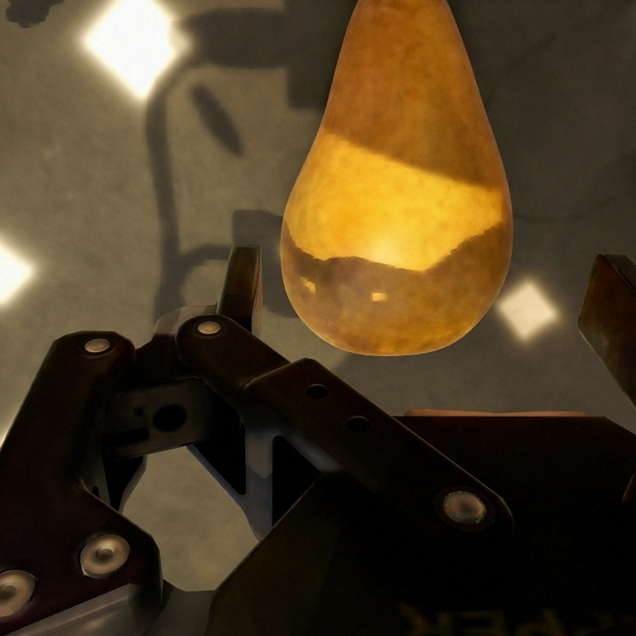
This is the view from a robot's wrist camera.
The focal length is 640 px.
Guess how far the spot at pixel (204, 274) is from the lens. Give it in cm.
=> Estimated at 22.5 centimetres.
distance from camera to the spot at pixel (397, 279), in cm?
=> I'd estimate 15.6 centimetres.
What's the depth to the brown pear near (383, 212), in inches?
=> Looks like 6.0 inches.
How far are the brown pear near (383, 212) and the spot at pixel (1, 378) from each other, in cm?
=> They're about 17.0 centimetres apart.
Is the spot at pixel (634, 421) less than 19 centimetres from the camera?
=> Nope
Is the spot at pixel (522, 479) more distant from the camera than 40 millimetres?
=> Yep
